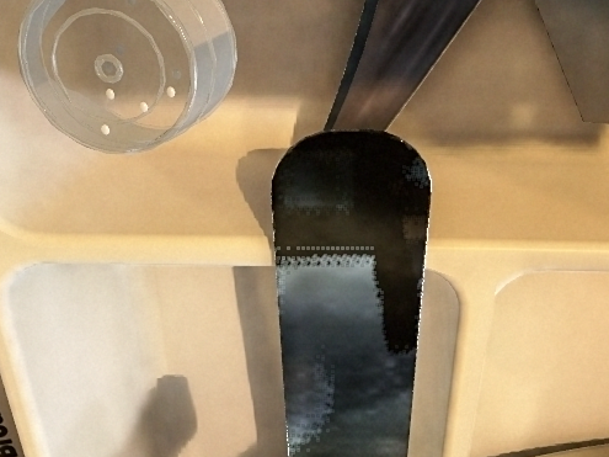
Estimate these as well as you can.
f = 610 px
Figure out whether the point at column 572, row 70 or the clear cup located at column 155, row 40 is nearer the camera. The clear cup located at column 155, row 40 is closest.
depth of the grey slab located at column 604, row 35 Depth: 5.0 inches.
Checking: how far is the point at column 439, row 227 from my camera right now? About 4.4 inches.
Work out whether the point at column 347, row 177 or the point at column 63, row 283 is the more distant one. It would be the point at column 63, row 283.
